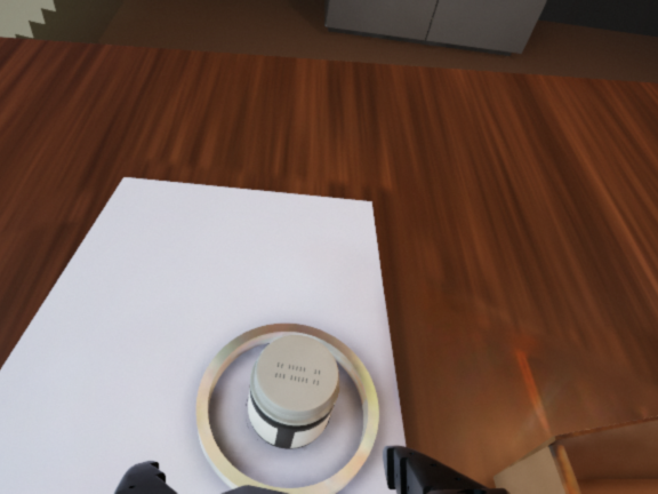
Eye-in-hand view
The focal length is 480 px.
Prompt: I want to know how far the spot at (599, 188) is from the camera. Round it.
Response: The camera is 0.42 metres from the spot at (599, 188).

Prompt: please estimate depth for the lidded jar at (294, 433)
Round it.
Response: Around 0.22 metres.

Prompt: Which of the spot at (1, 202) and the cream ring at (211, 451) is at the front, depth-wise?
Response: The cream ring at (211, 451) is closer.

